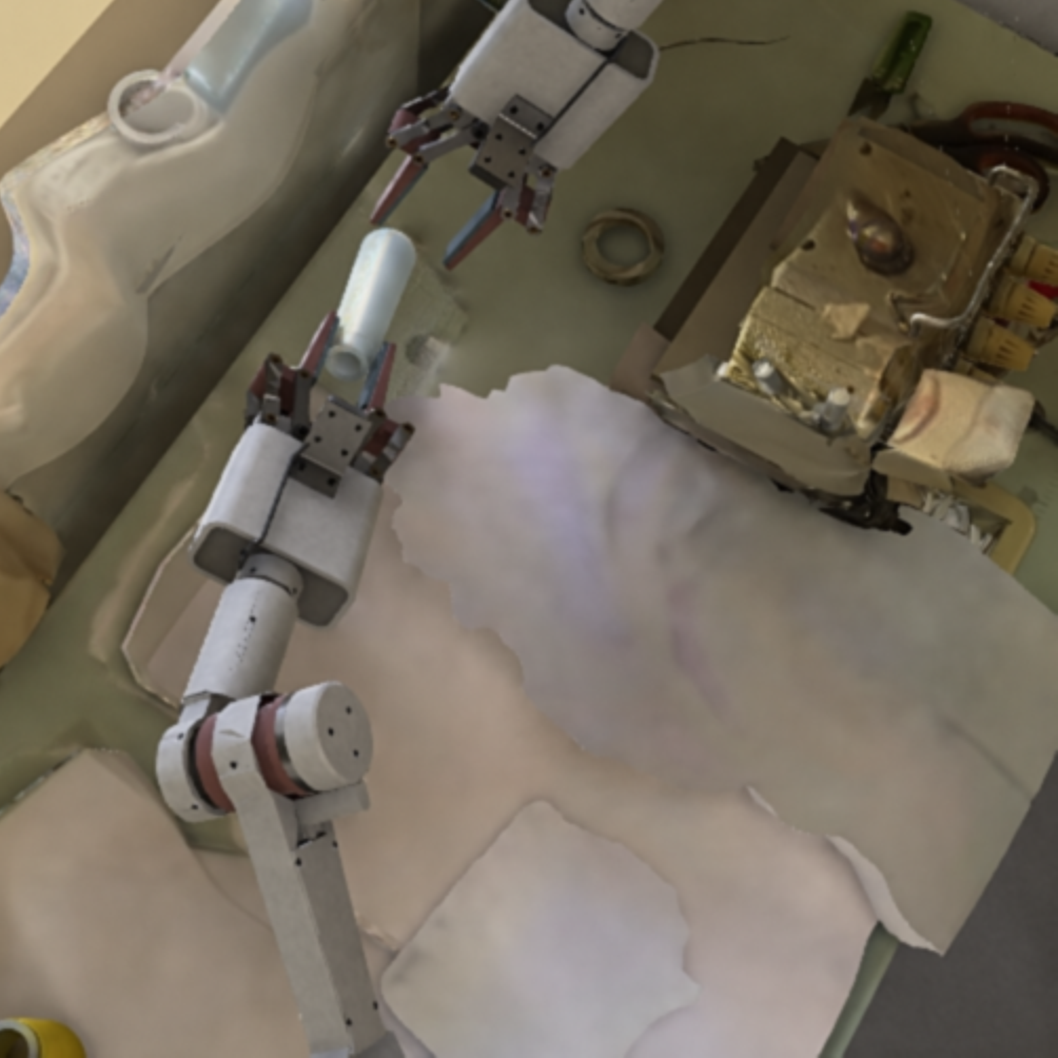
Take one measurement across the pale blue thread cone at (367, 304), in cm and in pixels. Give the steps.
Actual size: about 3.2 cm
Opposite edges: (343, 296), (393, 314)
Apparent size = sqrt((393 - 343)^2 + (314 - 296)^2) = 53 px
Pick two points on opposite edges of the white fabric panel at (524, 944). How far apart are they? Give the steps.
Actual size: about 13.5 cm
Opposite edges: (455, 883), (634, 1042)
Apparent size = sqrt((634 - 455)^2 + (1042 - 883)^2) = 239 px
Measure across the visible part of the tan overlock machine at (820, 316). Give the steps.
Actual size: about 21.0 cm
Opposite edges: (749, 450), (915, 139)
Apparent size = sqrt((915 - 749)^2 + (450 - 139)^2) = 353 px
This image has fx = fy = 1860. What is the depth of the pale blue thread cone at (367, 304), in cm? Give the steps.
Distance = focal length * actual size / apparent size = 1860 * 3.2 / 53 = 112.3 cm
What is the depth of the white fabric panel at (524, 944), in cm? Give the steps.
Distance = focal length * actual size / apparent size = 1860 * 13.5 / 239 = 105.1 cm
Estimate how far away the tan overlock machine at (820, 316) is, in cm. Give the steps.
Distance = focal length * actual size / apparent size = 1860 * 21.0 / 353 = 110.7 cm
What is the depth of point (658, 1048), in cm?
106.6
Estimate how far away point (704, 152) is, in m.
1.331
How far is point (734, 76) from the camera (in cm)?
135.7
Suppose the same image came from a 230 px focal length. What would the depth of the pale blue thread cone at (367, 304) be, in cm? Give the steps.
Distance = focal length * actual size / apparent size = 230 * 3.2 / 53 = 13.9 cm
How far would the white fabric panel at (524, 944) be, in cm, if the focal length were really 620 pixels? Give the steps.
Distance = focal length * actual size / apparent size = 620 * 13.5 / 239 = 35.0 cm
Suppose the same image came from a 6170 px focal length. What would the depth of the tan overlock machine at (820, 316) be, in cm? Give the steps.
Distance = focal length * actual size / apparent size = 6170 * 21.0 / 353 = 367.1 cm
